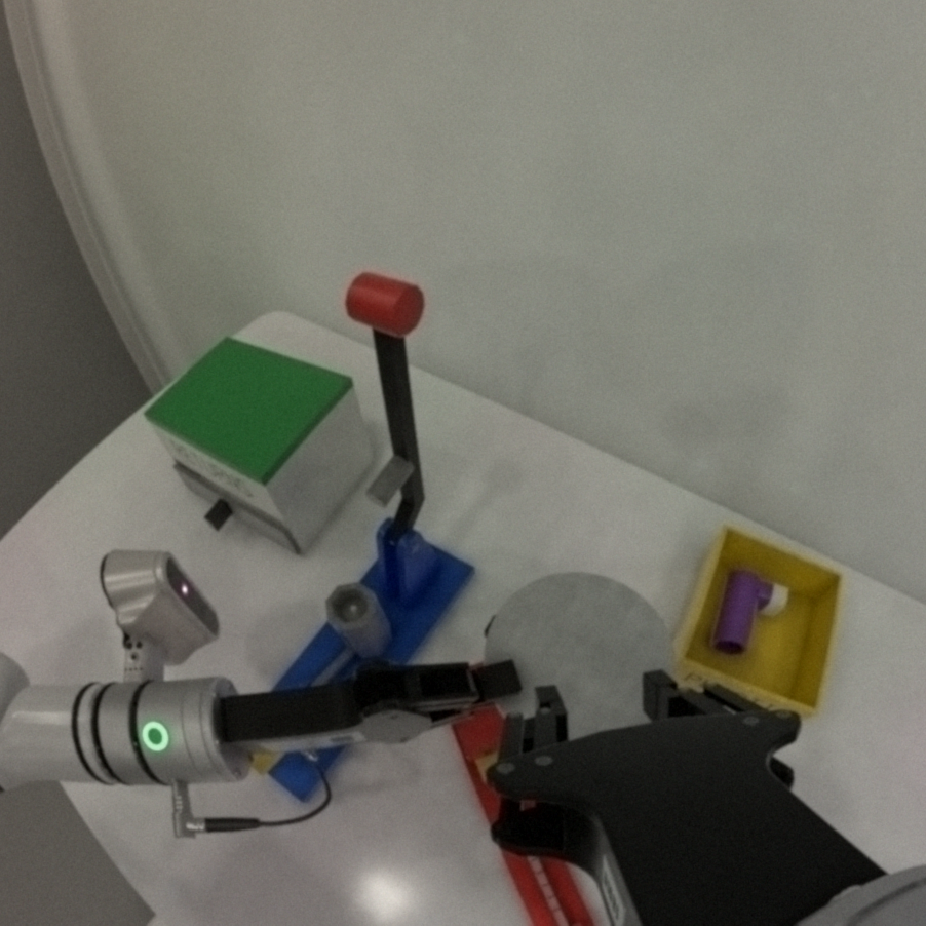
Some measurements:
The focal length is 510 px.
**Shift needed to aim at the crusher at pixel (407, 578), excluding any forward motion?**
To face the crusher head-on, the hand should translate 101 millimetres to the left and 21 millimetres up.

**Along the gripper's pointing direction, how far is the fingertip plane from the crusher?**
The axial distance from the jaws to the crusher is 185 millimetres.

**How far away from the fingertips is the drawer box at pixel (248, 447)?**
From the end effector fingertips to the drawer box it is 317 millimetres.

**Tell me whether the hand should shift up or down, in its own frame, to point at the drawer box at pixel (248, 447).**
In the end effector's frame, the vertical direction toward the drawer box at pixel (248, 447) is up.

